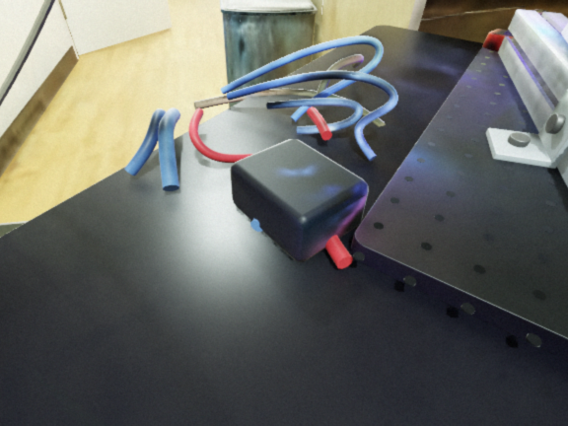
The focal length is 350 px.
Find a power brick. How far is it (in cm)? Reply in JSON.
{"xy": [290, 197], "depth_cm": 16.6}
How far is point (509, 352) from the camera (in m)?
0.15
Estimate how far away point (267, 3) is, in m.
0.93
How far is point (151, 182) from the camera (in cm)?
22.2
